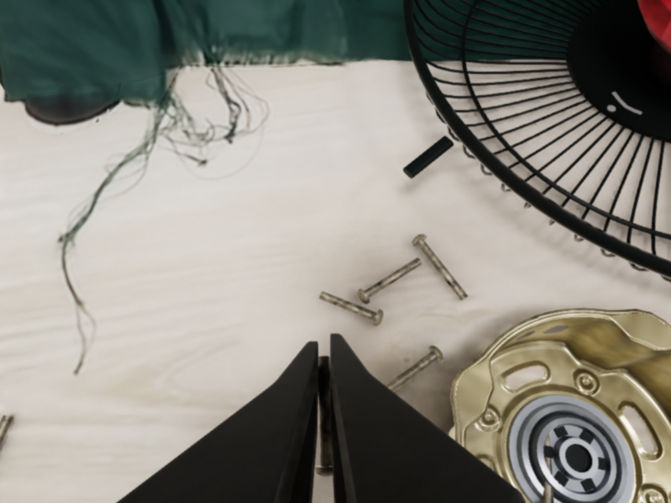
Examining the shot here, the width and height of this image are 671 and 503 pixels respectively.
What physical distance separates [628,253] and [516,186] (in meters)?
0.04

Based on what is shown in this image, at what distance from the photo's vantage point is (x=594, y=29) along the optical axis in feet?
0.76

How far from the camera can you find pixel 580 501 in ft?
0.44

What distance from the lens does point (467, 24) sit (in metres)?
0.23

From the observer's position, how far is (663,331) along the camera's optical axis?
0.429 feet

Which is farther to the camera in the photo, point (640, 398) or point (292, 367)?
point (640, 398)

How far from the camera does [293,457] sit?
63mm

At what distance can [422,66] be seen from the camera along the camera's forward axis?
179mm

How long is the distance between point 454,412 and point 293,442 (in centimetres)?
7.7

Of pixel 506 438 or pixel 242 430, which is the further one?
pixel 506 438

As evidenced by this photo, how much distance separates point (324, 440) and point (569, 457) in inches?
3.57

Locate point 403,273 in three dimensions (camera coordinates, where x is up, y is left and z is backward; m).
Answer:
(-0.010, -0.030, -0.175)

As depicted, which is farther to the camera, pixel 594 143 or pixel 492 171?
pixel 594 143

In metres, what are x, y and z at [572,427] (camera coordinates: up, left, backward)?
(-0.064, -0.086, -0.144)

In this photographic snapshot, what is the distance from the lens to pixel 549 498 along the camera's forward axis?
134 millimetres

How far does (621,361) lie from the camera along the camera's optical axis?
0.14m

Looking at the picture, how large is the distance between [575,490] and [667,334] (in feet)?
0.20
